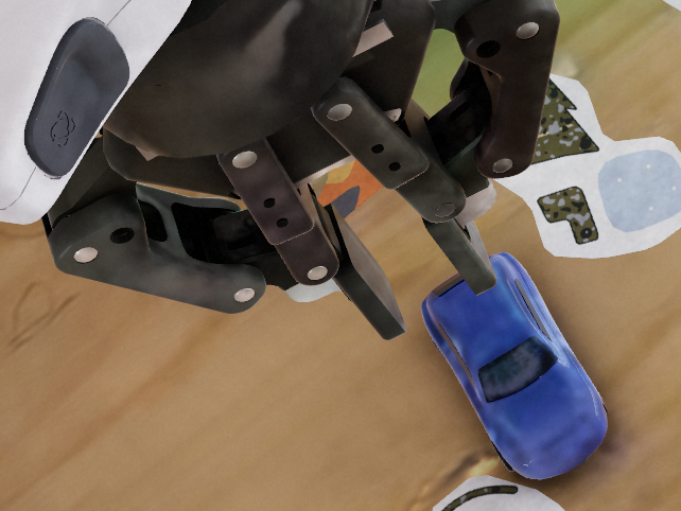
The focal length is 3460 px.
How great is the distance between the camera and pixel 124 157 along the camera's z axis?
2.620 feet

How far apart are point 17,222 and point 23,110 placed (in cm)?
2.4

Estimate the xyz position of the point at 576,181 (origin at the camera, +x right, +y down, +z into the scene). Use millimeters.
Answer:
(68, -21, 992)

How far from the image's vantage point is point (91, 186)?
0.813m

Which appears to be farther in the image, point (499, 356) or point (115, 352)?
point (115, 352)

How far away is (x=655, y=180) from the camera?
98.2 cm

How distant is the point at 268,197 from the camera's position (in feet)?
2.667

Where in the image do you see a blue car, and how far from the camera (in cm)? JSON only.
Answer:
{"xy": [541, 375], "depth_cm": 95.9}

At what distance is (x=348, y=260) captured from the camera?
85.4cm

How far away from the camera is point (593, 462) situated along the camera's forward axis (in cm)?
94.5

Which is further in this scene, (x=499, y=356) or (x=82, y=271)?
(x=499, y=356)

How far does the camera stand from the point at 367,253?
2.896ft

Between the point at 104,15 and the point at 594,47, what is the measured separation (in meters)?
0.340

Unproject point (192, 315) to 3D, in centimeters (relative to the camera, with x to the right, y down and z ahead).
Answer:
(-4.4, 1.8, 102.0)

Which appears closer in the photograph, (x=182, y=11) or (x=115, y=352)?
(x=182, y=11)

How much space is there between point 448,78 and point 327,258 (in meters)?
0.194

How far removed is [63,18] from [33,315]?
363 mm

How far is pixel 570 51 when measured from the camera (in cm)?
101.5
